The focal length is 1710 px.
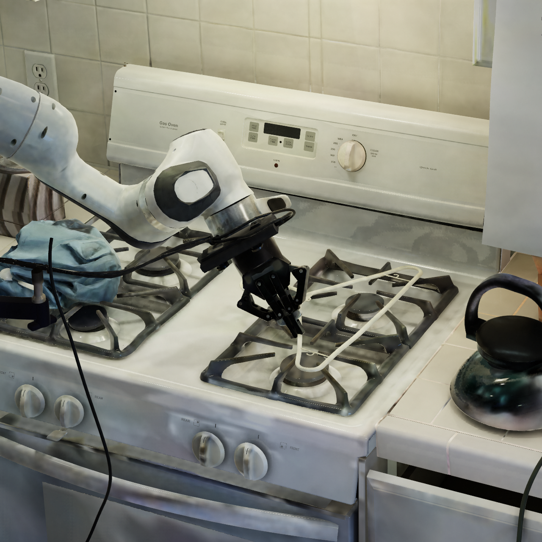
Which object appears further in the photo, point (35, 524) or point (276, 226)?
point (35, 524)

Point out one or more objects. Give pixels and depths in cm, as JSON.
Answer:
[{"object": "stove knob", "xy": [210, 455], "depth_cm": 259.3}, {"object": "stove grate", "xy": [171, 296], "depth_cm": 287.1}, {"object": "white hanger", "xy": [299, 344], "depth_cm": 262.3}]

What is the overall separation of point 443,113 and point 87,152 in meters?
0.80

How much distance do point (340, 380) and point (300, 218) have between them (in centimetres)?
46.0

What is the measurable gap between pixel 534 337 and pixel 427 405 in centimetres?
19.0

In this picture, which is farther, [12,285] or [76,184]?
[12,285]

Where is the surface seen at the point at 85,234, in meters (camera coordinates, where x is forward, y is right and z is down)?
(2.918, -0.317, -0.063)

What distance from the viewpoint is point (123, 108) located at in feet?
10.21

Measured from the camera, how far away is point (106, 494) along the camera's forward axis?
7.351ft

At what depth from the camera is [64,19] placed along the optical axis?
10.594ft

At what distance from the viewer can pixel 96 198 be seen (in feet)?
8.59

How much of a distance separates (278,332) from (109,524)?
1.375ft

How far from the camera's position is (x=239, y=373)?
8.904 feet

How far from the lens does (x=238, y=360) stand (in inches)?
104.32

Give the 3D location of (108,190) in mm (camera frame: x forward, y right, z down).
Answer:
(2636, -252, -124)

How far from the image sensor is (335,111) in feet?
9.61

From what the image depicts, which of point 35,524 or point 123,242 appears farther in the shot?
point 123,242

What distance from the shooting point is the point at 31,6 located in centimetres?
325.0
